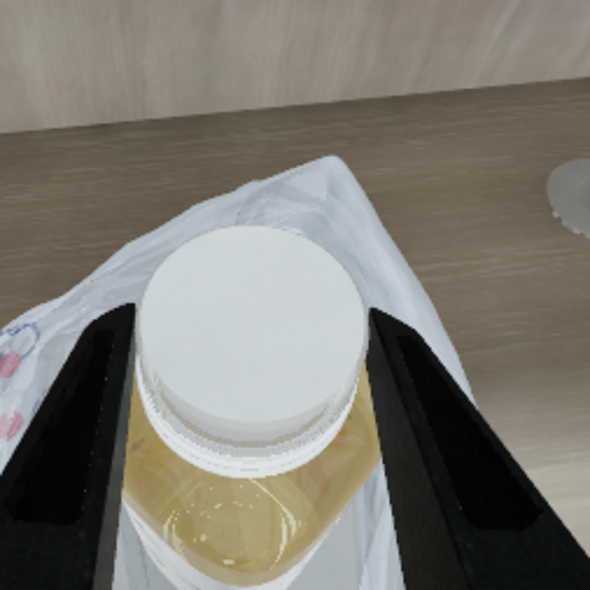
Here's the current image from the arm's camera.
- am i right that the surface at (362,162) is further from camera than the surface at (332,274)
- Yep.
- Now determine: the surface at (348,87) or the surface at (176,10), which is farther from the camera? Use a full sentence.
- For the surface at (348,87) versus the surface at (176,10), the deeper object is the surface at (348,87).
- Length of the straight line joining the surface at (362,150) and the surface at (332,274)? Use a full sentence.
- The direct distance between the surface at (362,150) and the surface at (332,274) works out to 28 centimetres.
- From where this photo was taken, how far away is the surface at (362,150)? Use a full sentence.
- Looking through the camera, the surface at (362,150) is about 39 centimetres away.
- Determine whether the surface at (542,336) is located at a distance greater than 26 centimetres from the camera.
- Yep.
